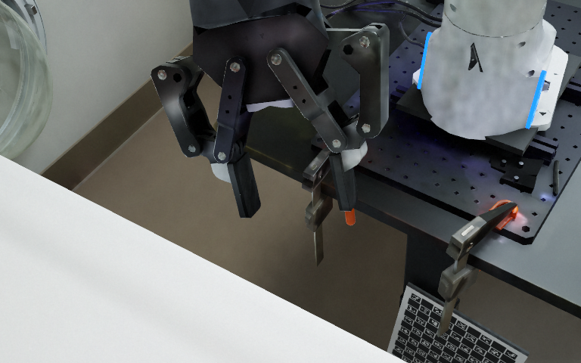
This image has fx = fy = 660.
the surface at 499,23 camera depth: 699mm
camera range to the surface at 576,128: 843mm
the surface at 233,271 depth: 1673mm
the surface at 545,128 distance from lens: 805mm
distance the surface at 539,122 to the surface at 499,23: 164mm
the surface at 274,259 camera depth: 1688mm
